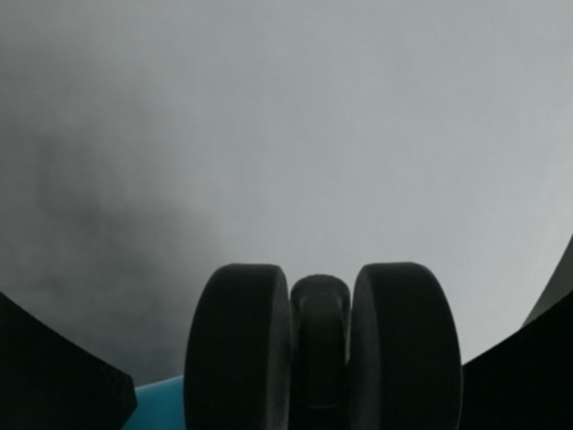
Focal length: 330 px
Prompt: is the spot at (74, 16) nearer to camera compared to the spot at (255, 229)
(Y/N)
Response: Y.

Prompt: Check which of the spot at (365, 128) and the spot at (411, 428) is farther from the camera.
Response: The spot at (365, 128).

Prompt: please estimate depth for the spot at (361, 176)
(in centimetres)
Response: 17.0 centimetres.

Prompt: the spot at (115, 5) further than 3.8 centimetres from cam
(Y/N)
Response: Y.

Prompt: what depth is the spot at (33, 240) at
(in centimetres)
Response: 12.1 centimetres.

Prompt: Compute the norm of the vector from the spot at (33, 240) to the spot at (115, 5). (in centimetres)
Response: 10.5 centimetres.

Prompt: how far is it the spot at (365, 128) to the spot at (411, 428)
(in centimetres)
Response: 13.6 centimetres.

